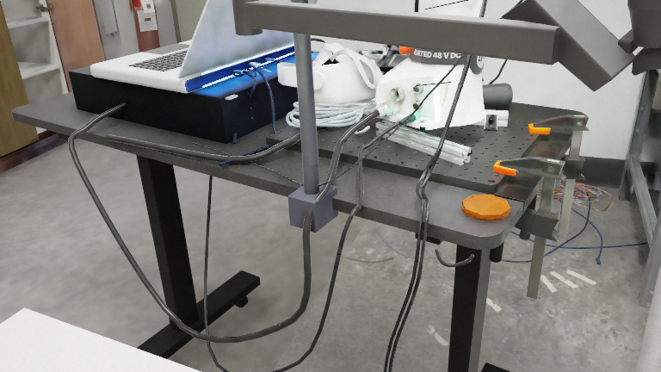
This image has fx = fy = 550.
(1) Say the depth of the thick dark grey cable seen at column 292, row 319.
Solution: Roughly 902 millimetres.
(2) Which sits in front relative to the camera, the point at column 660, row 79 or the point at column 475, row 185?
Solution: The point at column 475, row 185 is closer to the camera.
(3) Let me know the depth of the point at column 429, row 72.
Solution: Maybe 942 millimetres.
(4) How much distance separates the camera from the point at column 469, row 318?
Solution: It's roughly 1088 millimetres from the lens.
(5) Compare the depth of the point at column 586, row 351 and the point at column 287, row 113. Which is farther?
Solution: The point at column 586, row 351, by depth.
